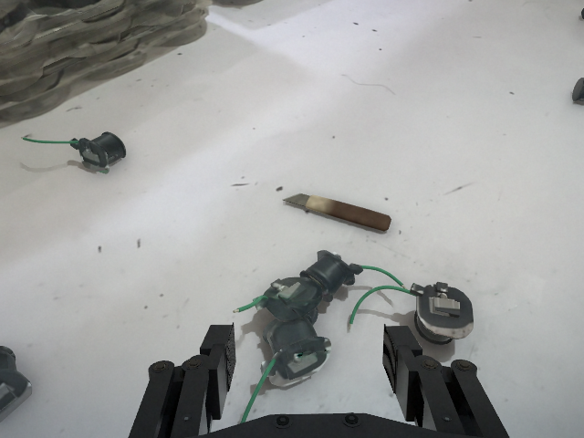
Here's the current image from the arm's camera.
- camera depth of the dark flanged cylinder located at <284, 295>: 27 centimetres.
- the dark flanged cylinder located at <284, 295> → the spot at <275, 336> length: 3 centimetres.
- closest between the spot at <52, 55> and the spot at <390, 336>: The spot at <390, 336>.
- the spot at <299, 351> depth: 24 centimetres.
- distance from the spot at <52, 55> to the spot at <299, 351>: 51 centimetres.
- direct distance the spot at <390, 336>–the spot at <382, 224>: 21 centimetres.
